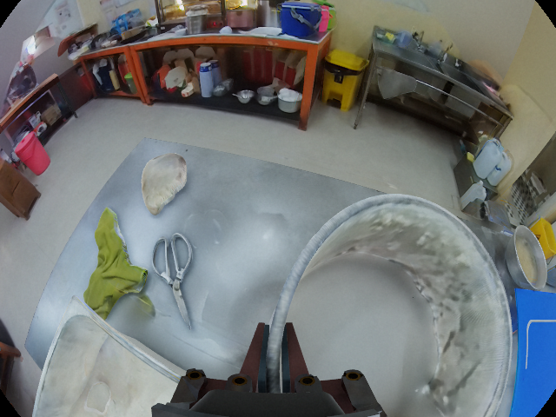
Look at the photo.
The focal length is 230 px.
### I want to know how far the green cloth at (121, 281) is from the camera. I need it in inches. Return JSON.
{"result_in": 15.0}

### When you look at this photo, can you tell me which of the two, the large off-white tub at (85, 332) or the metal bowl at (526, 268), is positioned farther away from the camera that took it? Return JSON.
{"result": "metal bowl"}

### Give an estimate of the distance between the point at (409, 238) and the point at (429, 282). I need it in inches. Return JSON.
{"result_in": 3.0}

### Camera distance of the silver kitchen scissors at (181, 271)? I need it in inches. Return JSON.
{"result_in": 16.6}

